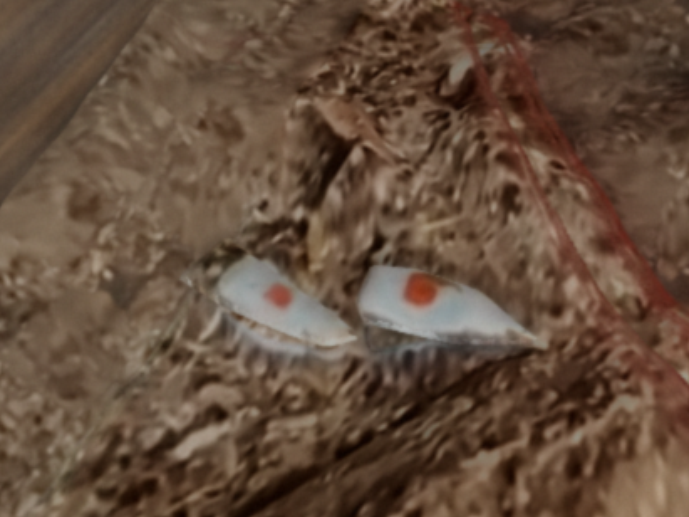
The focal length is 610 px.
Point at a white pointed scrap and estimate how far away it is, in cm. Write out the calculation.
Position in the image: (398, 299)
Endpoints: (360, 289), (524, 327)
Apparent span = sqrt((524 - 360)**2 + (327 - 289)**2) = 168 px
Real span ~ 7.8 cm
Distance = focal length * real span / apparent span = 610 * 7.8 / 168 = 28.3 cm
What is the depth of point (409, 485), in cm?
24.6
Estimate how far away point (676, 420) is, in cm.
24.2
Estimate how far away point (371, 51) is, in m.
0.36
